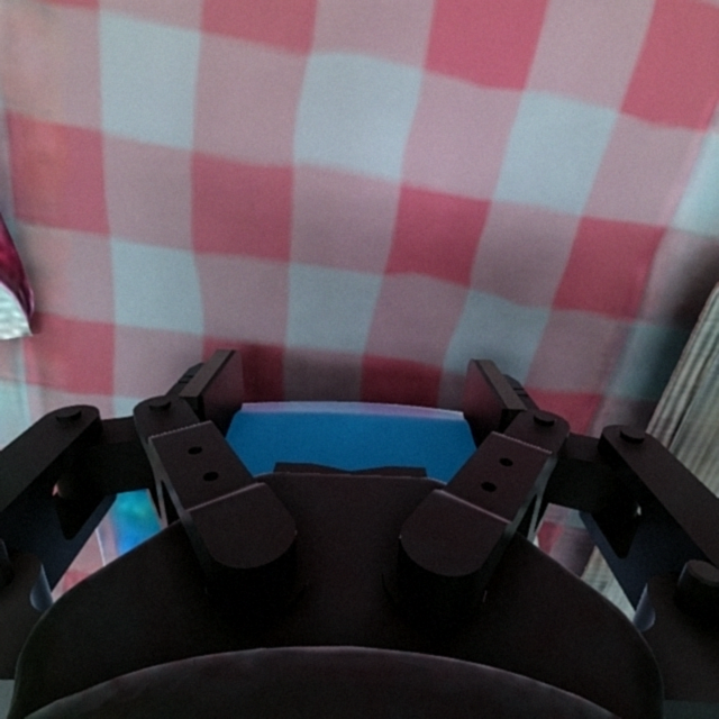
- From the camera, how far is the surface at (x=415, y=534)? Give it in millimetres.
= 61
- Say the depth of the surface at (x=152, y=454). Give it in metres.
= 0.087
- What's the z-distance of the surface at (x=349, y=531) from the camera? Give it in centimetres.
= 7.3
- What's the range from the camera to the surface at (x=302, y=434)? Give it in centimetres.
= 13.5
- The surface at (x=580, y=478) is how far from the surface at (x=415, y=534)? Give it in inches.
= 2.4
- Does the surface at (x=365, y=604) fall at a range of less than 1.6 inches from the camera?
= No.
